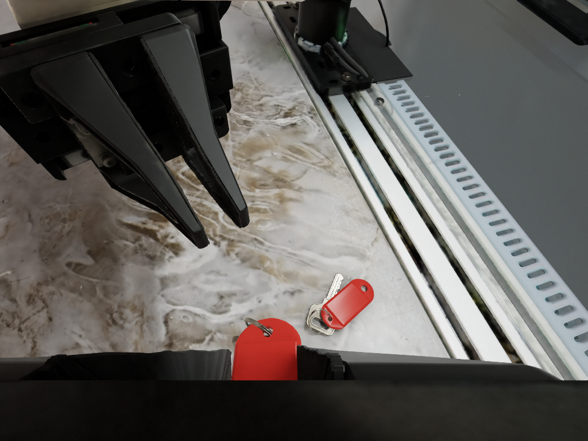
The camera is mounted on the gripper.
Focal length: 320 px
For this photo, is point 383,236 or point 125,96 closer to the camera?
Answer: Point 125,96 is closest.
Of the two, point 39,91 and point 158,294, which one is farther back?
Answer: Looks like point 158,294.
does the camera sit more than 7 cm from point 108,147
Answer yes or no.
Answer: Yes
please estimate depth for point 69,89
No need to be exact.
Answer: Close to 11 cm.
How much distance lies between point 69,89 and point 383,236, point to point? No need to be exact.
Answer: Estimated: 24 cm.
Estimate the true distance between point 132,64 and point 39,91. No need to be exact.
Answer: Best guess: 3 cm.
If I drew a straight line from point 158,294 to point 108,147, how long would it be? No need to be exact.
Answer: Close to 16 cm.
